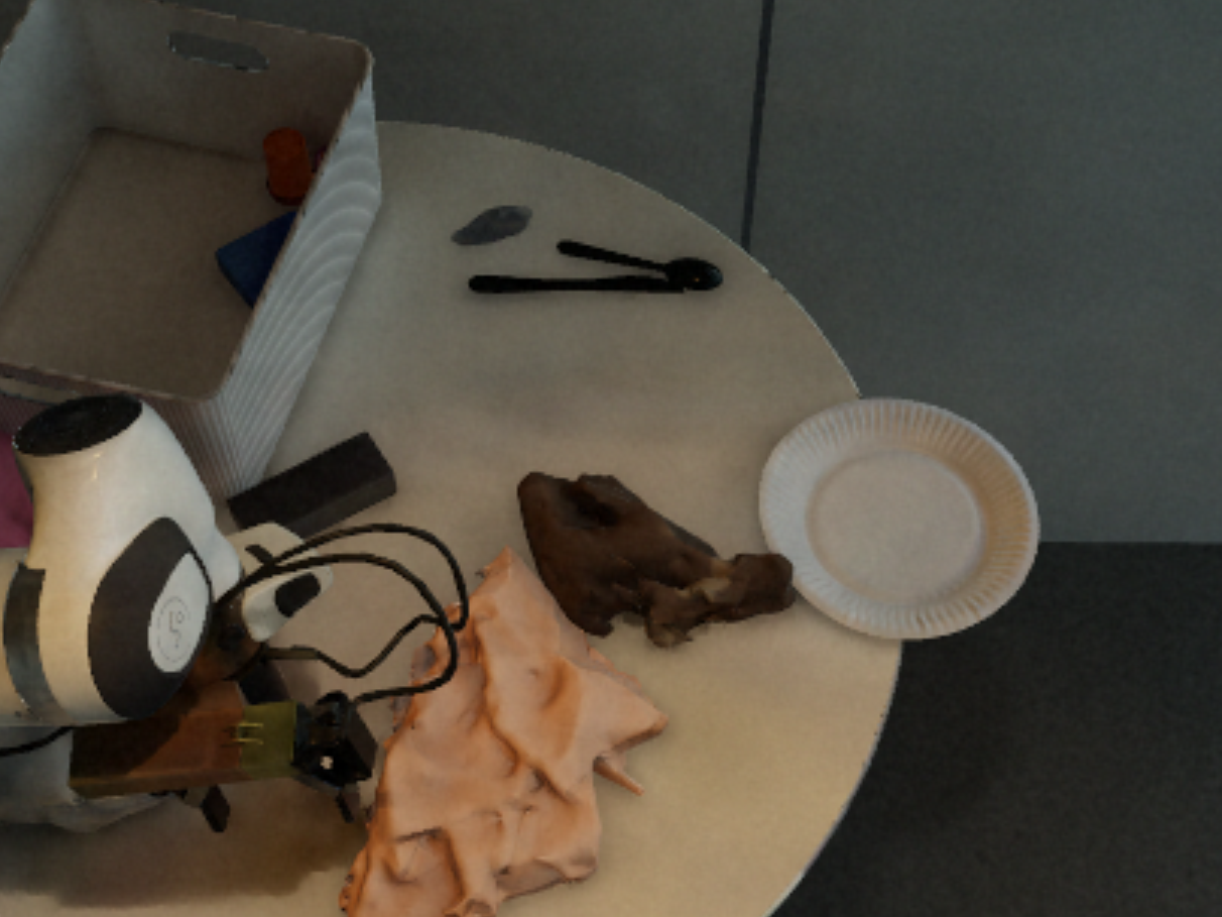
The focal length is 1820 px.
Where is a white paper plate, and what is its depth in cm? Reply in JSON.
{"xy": [875, 509], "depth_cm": 149.0}
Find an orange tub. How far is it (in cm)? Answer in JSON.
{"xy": [282, 164], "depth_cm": 157.4}
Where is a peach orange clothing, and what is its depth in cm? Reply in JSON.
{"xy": [500, 833], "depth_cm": 128.1}
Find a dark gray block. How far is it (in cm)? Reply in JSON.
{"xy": [325, 497], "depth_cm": 143.6}
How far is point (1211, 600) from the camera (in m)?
2.759
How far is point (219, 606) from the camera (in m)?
1.013
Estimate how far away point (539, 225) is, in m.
1.625
